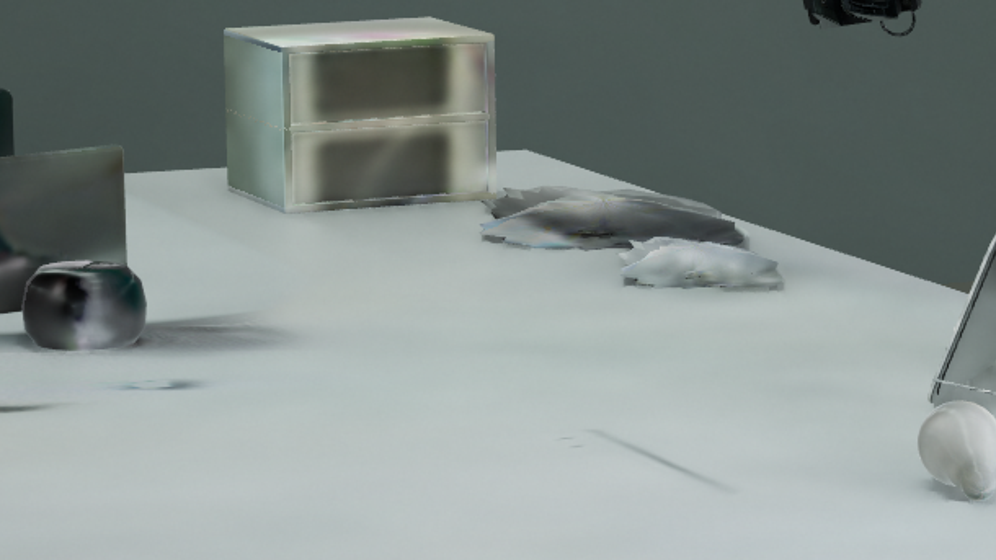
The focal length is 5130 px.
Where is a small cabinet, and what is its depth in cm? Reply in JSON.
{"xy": [435, 116], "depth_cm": 544.5}
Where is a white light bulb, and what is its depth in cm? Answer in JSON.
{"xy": [952, 426], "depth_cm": 389.5}
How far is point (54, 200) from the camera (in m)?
4.67
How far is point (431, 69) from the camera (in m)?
5.44
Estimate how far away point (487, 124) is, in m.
5.47
